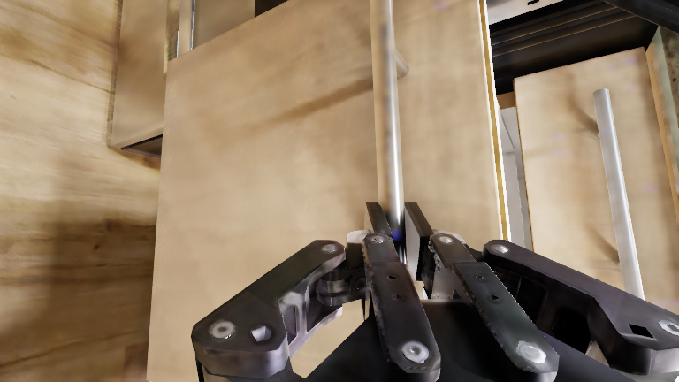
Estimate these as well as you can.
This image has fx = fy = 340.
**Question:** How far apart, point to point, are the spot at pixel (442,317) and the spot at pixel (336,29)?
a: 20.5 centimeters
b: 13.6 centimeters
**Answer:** a: 20.5 centimeters

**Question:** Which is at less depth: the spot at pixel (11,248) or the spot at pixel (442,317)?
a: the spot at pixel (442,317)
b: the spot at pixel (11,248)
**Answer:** a: the spot at pixel (442,317)

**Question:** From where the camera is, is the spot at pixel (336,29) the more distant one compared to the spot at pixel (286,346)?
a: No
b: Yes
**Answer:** b: Yes

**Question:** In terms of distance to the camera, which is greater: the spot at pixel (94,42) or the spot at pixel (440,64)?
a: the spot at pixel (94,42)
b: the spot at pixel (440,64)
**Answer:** a: the spot at pixel (94,42)

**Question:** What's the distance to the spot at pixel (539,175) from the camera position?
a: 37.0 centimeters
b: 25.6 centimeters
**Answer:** a: 37.0 centimeters

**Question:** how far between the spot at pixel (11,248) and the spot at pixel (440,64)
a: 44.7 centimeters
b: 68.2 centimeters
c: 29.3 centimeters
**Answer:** b: 68.2 centimeters

